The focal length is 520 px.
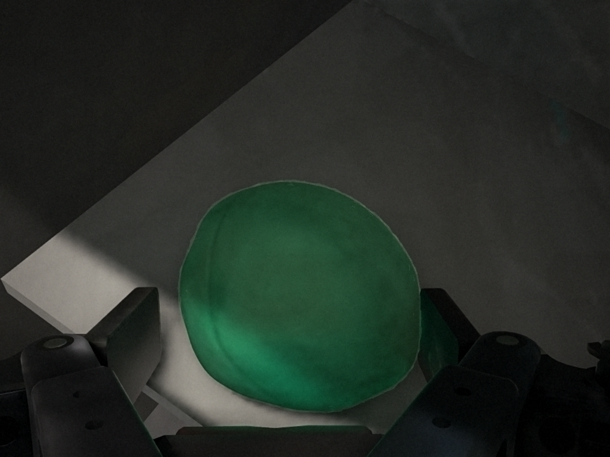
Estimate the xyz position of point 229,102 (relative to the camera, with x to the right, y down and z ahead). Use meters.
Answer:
(-0.034, -0.057, 0.234)

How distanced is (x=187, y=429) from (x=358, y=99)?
0.669ft

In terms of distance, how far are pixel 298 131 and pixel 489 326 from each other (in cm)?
11.4

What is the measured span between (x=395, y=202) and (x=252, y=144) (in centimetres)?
6.5

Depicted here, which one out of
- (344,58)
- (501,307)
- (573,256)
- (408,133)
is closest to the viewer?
(501,307)

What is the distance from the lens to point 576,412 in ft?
0.304

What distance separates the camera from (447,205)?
0.735 ft

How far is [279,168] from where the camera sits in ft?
0.711

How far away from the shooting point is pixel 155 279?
175 millimetres

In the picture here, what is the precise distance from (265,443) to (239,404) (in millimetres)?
86

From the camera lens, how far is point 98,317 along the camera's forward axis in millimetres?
163

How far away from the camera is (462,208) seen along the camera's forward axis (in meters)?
0.225

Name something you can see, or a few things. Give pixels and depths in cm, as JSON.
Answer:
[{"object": "green round plushy", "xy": [293, 330], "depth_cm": 11.6}]

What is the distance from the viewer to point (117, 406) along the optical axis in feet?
0.235

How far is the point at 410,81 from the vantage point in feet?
0.895

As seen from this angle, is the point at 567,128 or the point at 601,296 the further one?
the point at 567,128

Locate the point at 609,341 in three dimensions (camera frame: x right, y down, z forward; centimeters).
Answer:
(5.7, 2.1, 9.8)

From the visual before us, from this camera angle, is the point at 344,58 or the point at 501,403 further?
the point at 344,58
